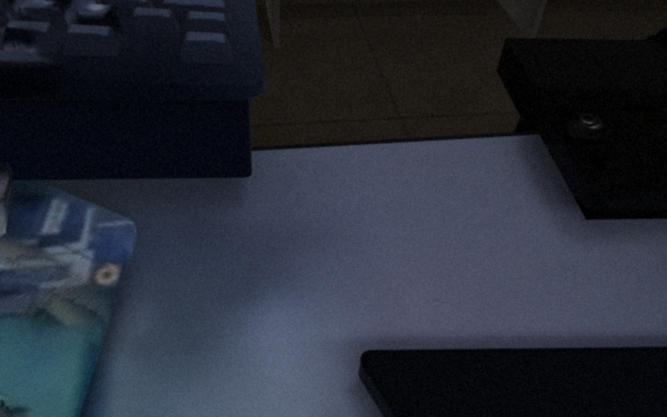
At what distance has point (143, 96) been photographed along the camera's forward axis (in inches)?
7.74

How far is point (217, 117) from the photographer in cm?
21.2

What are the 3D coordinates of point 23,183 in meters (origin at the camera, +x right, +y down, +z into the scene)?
(-0.120, -0.010, 0.231)

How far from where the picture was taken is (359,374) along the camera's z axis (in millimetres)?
180

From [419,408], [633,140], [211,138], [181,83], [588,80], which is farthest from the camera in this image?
[588,80]

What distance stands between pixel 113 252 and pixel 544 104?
0.189 m

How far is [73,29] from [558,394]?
0.191m

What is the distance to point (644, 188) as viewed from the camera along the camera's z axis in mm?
225

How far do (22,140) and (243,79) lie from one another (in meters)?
0.084

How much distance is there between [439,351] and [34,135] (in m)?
0.157

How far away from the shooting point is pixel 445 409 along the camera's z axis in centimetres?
16.3

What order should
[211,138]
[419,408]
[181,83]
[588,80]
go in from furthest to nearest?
[588,80], [211,138], [181,83], [419,408]

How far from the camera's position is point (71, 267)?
0.663 ft

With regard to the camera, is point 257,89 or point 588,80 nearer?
point 257,89

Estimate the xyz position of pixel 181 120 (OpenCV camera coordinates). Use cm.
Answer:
(-5.4, -3.1, 21.2)

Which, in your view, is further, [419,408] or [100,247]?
[100,247]

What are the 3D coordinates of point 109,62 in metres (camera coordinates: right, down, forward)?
(-0.075, -0.049, 0.198)

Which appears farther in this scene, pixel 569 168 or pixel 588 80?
pixel 588 80

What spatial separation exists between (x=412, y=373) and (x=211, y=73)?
0.382 feet

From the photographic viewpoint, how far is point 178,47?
0.698ft

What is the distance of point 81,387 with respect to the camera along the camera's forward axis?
171mm

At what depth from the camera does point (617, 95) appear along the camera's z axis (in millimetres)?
272
